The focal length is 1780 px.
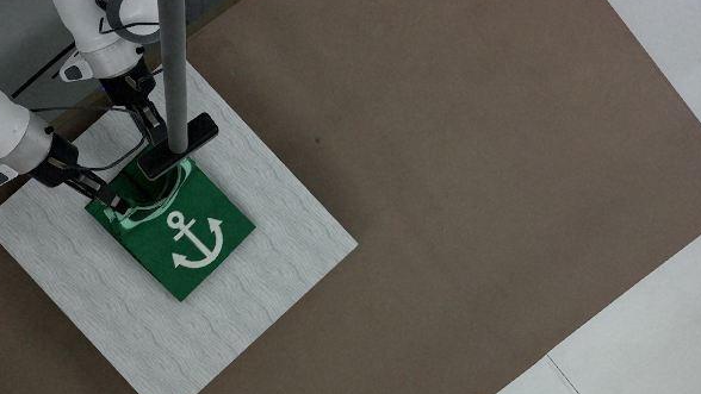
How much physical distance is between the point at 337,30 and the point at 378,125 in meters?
0.177

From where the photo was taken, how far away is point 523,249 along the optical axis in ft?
9.791

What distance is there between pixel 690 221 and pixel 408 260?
1.592 feet

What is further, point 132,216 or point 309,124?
point 309,124

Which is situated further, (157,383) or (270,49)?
(270,49)

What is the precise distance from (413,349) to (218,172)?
0.436m

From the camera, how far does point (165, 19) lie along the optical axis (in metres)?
1.444

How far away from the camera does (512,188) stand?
2.999m

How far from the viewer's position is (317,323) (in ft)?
9.632

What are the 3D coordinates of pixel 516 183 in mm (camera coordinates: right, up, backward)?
(280, 22, -3000)

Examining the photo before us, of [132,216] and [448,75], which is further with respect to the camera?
[448,75]

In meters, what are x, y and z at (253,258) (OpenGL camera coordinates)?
(-0.155, -0.099, -2.851)

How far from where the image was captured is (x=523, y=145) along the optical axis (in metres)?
3.012

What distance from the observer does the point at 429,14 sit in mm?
3032

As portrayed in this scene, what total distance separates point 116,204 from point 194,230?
0.168 metres

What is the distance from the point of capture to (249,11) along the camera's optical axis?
3006 millimetres

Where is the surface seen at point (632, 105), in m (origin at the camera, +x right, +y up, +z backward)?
(0.480, 0.156, -3.039)

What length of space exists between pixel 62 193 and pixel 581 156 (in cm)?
86.9

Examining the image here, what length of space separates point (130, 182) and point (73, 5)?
1.231 feet

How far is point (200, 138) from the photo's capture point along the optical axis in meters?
2.052

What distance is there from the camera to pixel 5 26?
372.8 cm
